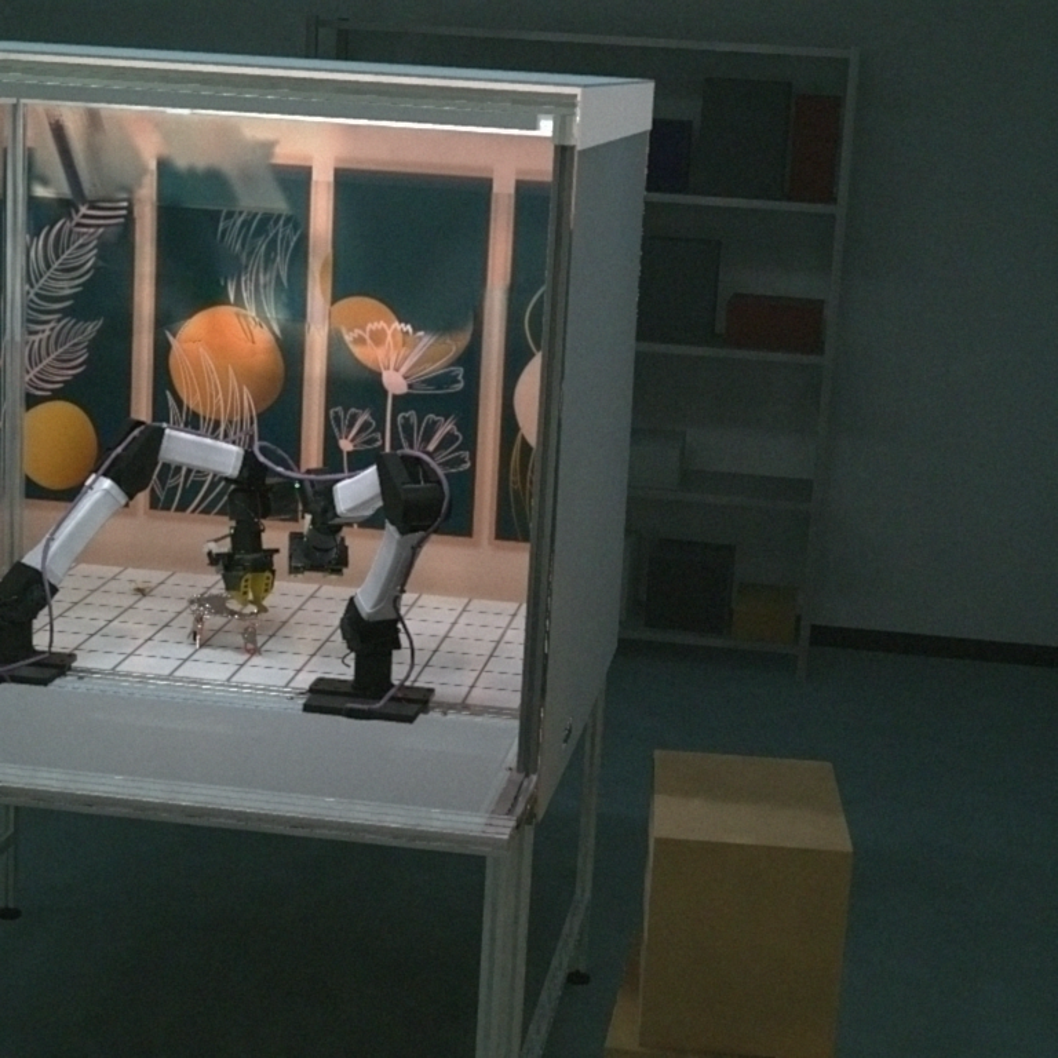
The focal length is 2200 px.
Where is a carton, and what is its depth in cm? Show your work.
Location: (718, 831)
Edge pixels: (643, 903), (847, 922)
Apparent size = sqrt((847 - 643)**2 + (922 - 903)**2) = 205 px
Actual size ~ 28.7 cm
Depth = focal length * actual size / apparent size = 2200 * 28.7 / 205 = 308.0 cm
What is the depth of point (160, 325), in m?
4.340
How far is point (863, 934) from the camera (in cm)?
478.9
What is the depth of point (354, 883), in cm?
490.9
